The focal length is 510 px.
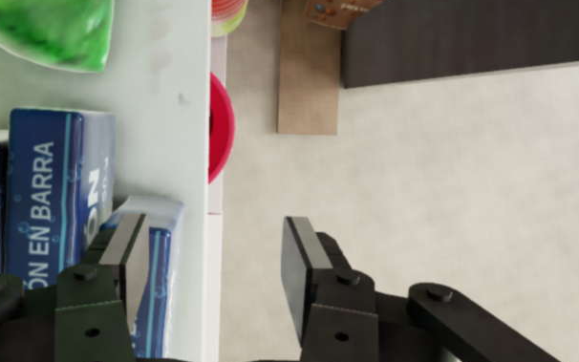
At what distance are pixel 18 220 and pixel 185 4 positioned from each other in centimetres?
12.6

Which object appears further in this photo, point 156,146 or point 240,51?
point 240,51

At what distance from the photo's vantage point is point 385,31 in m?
0.882

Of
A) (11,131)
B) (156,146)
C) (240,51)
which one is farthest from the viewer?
(240,51)

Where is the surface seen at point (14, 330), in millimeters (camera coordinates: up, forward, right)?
(-31, 102, -57)

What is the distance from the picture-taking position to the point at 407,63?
2.620 feet

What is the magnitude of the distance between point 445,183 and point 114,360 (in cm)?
126.0

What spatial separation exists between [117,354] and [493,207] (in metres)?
1.320

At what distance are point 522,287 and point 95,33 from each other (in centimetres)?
133.7

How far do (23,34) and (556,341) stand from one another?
4.835 ft

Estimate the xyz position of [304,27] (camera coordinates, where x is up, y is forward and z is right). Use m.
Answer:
(0.350, 1.153, 0.031)

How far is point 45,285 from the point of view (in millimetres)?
183

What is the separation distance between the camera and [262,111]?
119.1cm

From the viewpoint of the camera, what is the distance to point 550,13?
1.517 ft

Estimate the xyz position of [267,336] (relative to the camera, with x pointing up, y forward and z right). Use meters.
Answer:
(-0.377, 1.276, -0.060)

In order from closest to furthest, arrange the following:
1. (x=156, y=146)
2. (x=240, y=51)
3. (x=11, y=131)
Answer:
(x=11, y=131), (x=156, y=146), (x=240, y=51)

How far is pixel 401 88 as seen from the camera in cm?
122.7

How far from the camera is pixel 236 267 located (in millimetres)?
1241

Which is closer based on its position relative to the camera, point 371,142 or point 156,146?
point 156,146

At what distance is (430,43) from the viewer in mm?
709

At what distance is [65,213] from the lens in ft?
0.592

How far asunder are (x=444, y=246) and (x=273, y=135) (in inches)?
19.34
